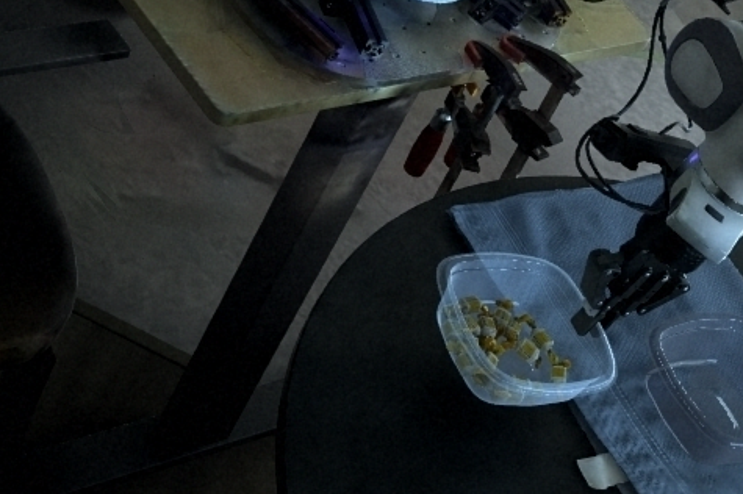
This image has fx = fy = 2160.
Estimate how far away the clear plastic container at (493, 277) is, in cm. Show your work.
Physical size ≈ 16.1 cm
Edge pixels: (504, 251), (542, 404)
Apparent size = √((542 − 504)² + (404 − 251)²) = 158 px
Depth = focal length × physical size / apparent size = 2160 × 16.1 / 158 = 220.1 cm
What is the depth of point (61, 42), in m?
3.354
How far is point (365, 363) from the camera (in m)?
2.060
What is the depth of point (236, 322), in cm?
274.2
